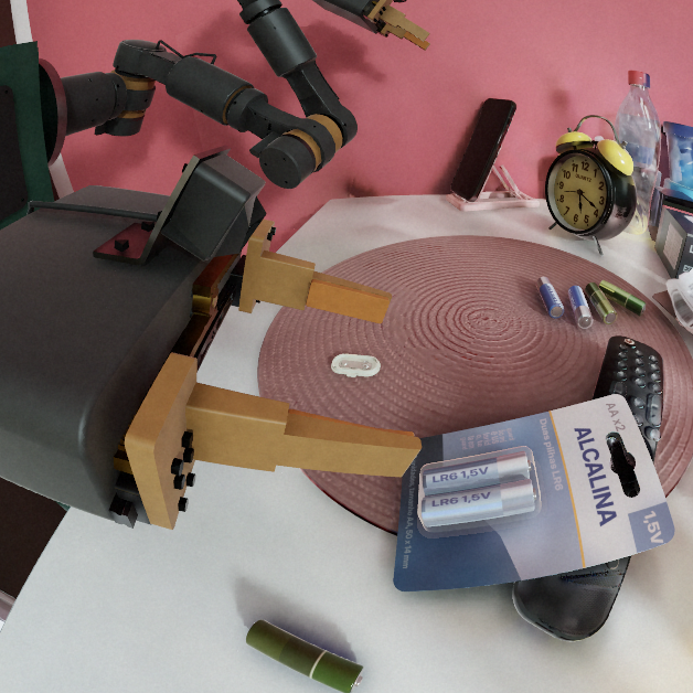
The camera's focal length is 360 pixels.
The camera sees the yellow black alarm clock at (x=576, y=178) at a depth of 33.5 cm.
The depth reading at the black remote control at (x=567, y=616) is 9.1 cm.
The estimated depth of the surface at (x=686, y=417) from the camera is 16.3 cm.
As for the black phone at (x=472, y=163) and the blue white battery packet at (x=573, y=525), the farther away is the black phone.
